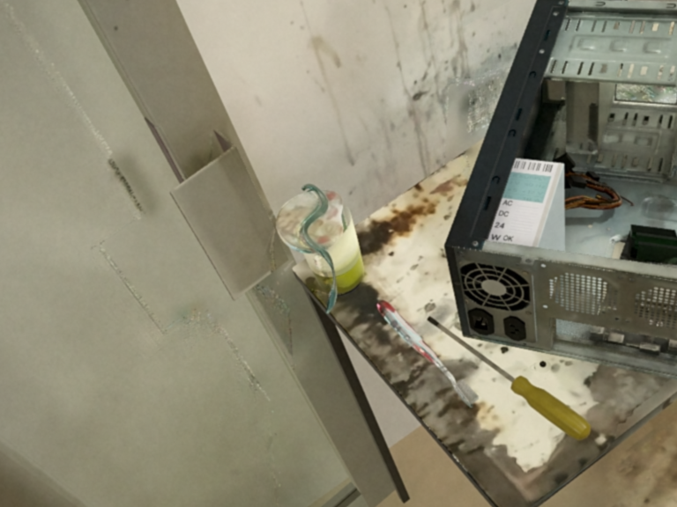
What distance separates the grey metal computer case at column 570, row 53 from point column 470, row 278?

roughly 299 millimeters

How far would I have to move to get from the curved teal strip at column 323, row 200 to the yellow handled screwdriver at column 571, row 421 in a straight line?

Roughly 368 millimeters in a straight line.

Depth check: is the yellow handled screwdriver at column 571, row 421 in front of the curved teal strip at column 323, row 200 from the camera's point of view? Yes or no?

Yes.

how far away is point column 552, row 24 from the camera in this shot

It's roughly 960 millimeters from the lens.

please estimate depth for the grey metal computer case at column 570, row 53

943 millimeters.

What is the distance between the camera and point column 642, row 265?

I'd estimate 725 millimeters.

